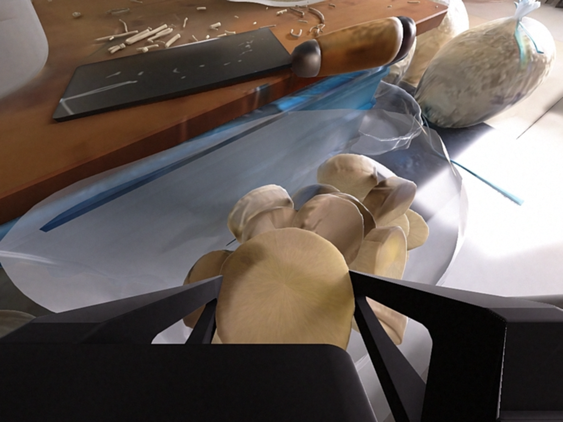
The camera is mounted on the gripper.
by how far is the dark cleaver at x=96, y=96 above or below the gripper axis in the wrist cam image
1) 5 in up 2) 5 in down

1

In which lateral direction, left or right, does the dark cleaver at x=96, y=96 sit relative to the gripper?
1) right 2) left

2

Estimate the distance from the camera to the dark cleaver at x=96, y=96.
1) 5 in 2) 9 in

1

